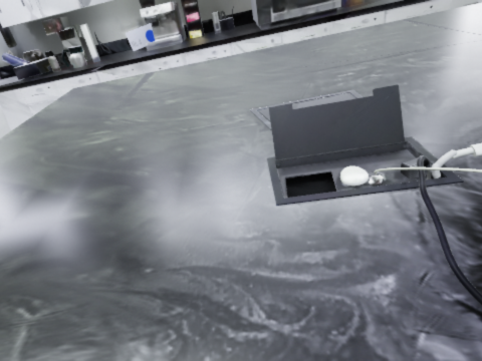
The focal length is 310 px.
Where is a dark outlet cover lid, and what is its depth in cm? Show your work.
Position in the image: (290, 139)
Edge pixels: (272, 131), (401, 113)
Size in the image = sqrt((401 - 272)**2 + (131 - 113)**2) = 130 px
True size ~ 19.6 cm
Distance = focal length * true size / size in the image = 310 * 19.6 / 130 = 46.7 cm
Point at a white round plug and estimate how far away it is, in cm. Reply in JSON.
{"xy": [359, 175], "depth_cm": 43.5}
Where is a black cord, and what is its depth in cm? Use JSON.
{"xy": [453, 263], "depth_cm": 27.3}
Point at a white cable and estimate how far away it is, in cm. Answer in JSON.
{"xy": [479, 149], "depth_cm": 37.0}
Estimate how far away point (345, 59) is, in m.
0.92
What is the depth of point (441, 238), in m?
0.29
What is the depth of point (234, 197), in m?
0.46
